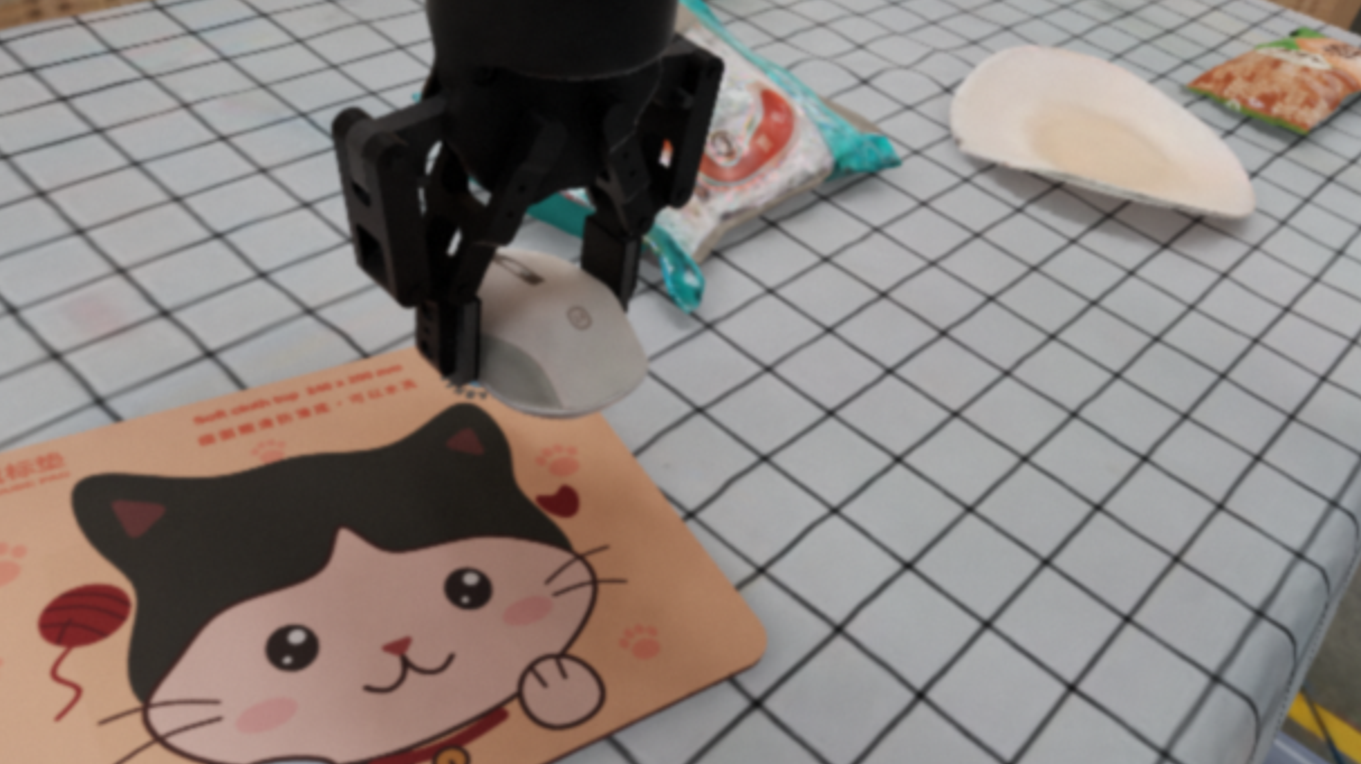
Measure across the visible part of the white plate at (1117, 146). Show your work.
True size ≈ 19.6 cm
Edge pixels: (958, 87), (1239, 163)
Size in pixels = √((1239 - 958)² + (163 - 87)²) = 291 px
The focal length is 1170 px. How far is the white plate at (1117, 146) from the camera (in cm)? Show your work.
Depth = focal length × true size / size in pixels = 1170 × 19.6 / 291 = 78.8 cm
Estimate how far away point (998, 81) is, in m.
0.799
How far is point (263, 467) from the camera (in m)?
0.451
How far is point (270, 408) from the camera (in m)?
0.475
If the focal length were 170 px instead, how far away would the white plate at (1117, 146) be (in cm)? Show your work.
Depth = focal length × true size / size in pixels = 170 × 19.6 / 291 = 11.5 cm
